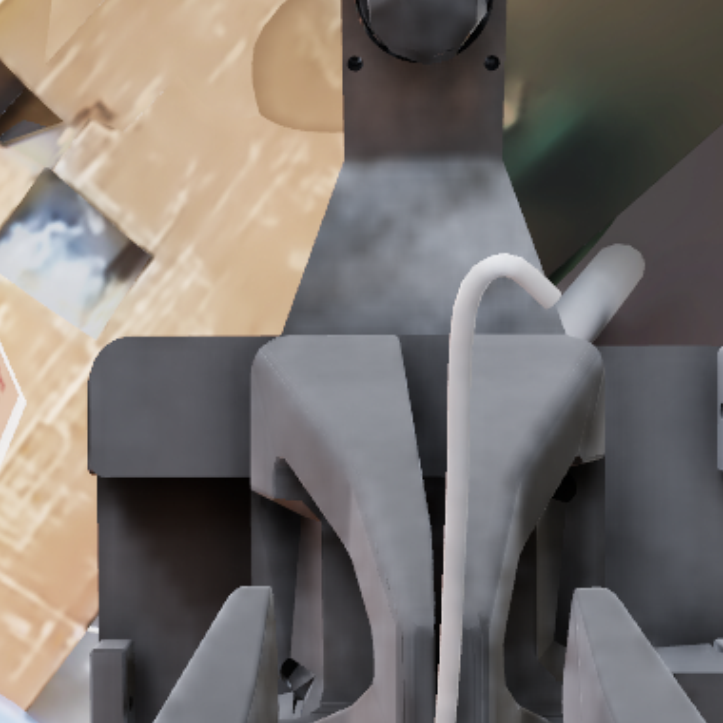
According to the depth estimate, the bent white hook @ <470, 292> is 123 millimeters from the camera.
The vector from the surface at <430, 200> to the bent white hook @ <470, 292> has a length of 124 millimeters.
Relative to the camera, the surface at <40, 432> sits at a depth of 1316 millimeters.
